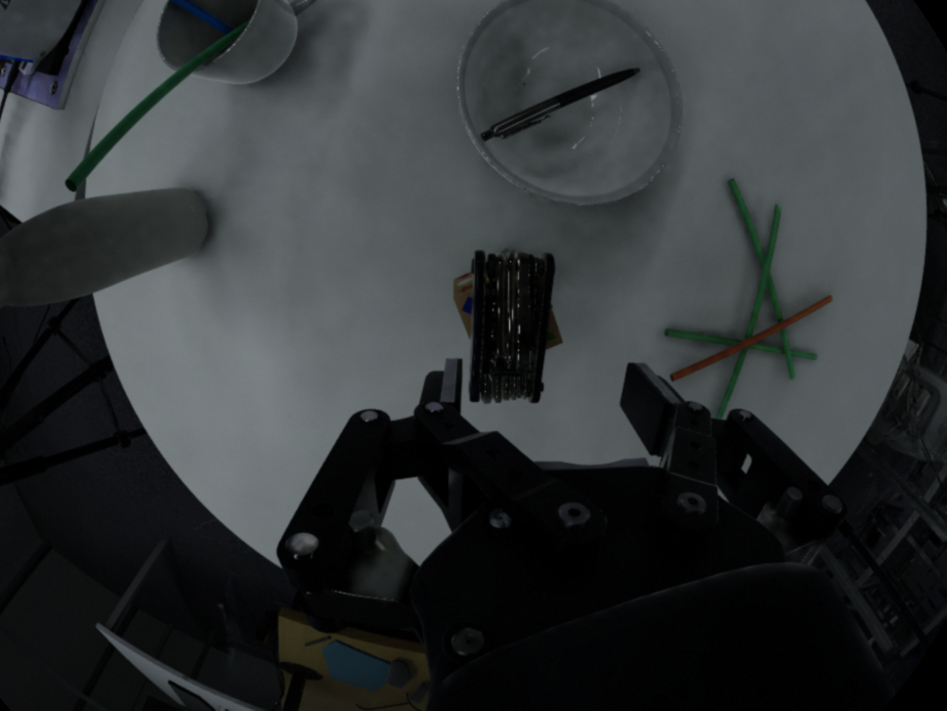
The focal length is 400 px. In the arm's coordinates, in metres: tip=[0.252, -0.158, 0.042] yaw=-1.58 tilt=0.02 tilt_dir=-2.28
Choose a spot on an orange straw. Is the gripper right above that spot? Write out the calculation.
Orange straw: at (724, 353)
Where the gripper would land: (528, 342)
Error right in the image ≈ 0.228 m
Error up in the image ≈ -0.054 m
Image right, in the arm's axes = (cos(yaw), sin(yaw)) = (cos(-1.58), sin(-1.58)) = (-0.009, -1.000)
Image up, in the arm's axes = (-sin(yaw), cos(yaw)) = (1.000, -0.009)
Move = error right × image right + error up × image up = 0.228 × (-0.009, -1.000) + (-0.054) × (1.000, -0.009) = (-0.056, -0.228) m
New position = tip + move = (0.252, -0.158) + (-0.056, -0.228) = (0.196, -0.386) m
Distance to move = √((-0.056)² + (-0.228)²) = 0.235 m
Lined up (within 0.02 m)? 0.235 ≥ 0.02, so no
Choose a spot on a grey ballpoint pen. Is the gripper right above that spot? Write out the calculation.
Grey ballpoint pen: at (517, 121)
Where the gripper would land: (528, 342)
Error right in the image ≈ 0.000 m
Error up in the image ≈ 0.123 m
Image right, in the arm's axes = (cos(yaw), sin(yaw)) = (cos(-1.58), sin(-1.58)) = (-0.009, -1.000)
Image up, in the arm's axes = (-sin(yaw), cos(yaw)) = (1.000, -0.009)
Move = error right × image right + error up × image up = 0.000 × (-0.009, -1.000) + 0.123 × (1.000, -0.009) = (0.123, -0.001) m
New position = tip + move = (0.252, -0.158) + (0.123, -0.001) = (0.375, -0.159) m
Distance to move = √(0.123² + (-0.001)²) = 0.123 m
Lined up (within 0.02 m)? 0.123 ≥ 0.02, so no
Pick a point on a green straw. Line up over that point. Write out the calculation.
Green straw: at (757, 297)
Where the gripper would land: (528, 342)
Error right in the image ≈ 0.265 m
Error up in the image ≈ 0.002 m
Image right, in the arm's axes = (cos(yaw), sin(yaw)) = (cos(-1.58), sin(-1.58)) = (-0.009, -1.000)
Image up, in the arm's axes = (-sin(yaw), cos(yaw)) = (1.000, -0.009)
Move = error right × image right + error up × image up = 0.265 × (-0.009, -1.000) + 0.002 × (1.000, -0.009) = (0.000, -0.265) m
New position = tip + move = (0.252, -0.158) + (0.000, -0.265) = (0.252, -0.423) m
Distance to move = √(0.000² + (-0.265)²) = 0.265 m
Lined up already (within 0.02 m)? 0.265 ≥ 0.02, so no
